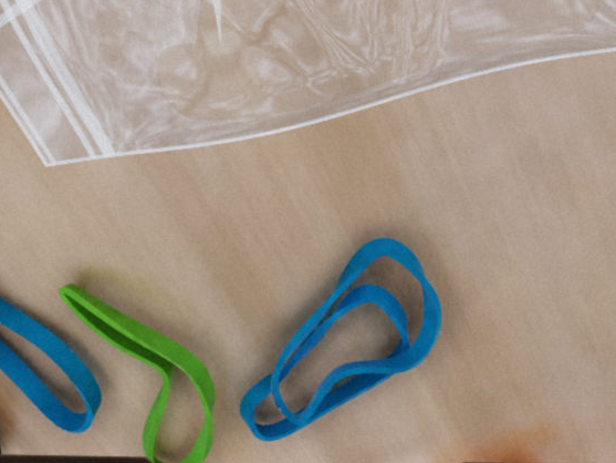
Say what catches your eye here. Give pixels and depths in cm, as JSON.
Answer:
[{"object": "blue rubber band", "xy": [70, 369], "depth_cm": 15.7}]

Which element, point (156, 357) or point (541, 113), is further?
point (156, 357)

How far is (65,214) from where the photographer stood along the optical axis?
14.5 centimetres

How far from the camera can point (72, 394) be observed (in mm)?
168

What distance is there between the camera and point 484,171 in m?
0.14

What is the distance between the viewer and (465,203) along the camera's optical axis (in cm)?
14.3

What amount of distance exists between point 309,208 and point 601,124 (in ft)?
0.26

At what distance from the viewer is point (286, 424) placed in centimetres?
16.7

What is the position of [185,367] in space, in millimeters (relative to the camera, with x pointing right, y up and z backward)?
(-34, -37, -149)

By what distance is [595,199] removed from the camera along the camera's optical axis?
0.469 ft

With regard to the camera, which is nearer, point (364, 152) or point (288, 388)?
point (364, 152)

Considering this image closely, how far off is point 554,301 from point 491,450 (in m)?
0.06

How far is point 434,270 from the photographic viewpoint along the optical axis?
151 millimetres

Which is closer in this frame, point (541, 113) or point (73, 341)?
point (541, 113)

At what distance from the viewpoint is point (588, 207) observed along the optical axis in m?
0.14

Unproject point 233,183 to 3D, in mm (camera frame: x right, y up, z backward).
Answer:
(-20, 13, -142)

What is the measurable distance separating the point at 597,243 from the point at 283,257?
3.49 inches

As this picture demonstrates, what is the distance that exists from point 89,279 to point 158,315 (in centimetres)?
2.2
